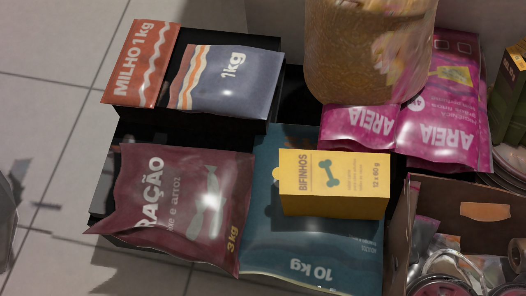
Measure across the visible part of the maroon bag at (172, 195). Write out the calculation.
Physical size ~ 29.8 cm
Edges: (116, 179), (246, 217)
Size in the image = sqrt((246 - 116)**2 + (217 - 179)**2) = 135 px
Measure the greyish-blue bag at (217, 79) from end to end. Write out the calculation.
Physical size ~ 21.1 cm
Edges: (177, 73), (275, 88)
Size in the image = sqrt((275 - 177)**2 + (88 - 73)**2) = 99 px
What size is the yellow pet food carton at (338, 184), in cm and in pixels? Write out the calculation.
Physical size ~ 19.9 cm
Edges: (279, 182), (389, 187)
Size in the image = sqrt((389 - 279)**2 + (187 - 182)**2) = 110 px
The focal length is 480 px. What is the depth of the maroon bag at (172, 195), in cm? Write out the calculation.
Depth = focal length * physical size / size in the image = 480 * 29.8 / 135 = 106.0 cm
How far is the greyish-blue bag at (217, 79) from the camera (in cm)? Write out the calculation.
Depth = focal length * physical size / size in the image = 480 * 21.1 / 99 = 102.3 cm
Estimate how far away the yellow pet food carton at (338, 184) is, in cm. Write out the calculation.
Depth = focal length * physical size / size in the image = 480 * 19.9 / 110 = 86.8 cm
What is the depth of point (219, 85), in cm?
97.0
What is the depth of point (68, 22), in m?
1.591
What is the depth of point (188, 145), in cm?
110.3
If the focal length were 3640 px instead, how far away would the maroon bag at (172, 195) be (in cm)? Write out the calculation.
Depth = focal length * physical size / size in the image = 3640 * 29.8 / 135 = 803.5 cm
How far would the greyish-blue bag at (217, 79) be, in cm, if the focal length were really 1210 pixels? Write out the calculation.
Depth = focal length * physical size / size in the image = 1210 * 21.1 / 99 = 257.9 cm
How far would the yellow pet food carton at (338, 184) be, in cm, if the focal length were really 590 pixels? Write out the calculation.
Depth = focal length * physical size / size in the image = 590 * 19.9 / 110 = 106.7 cm
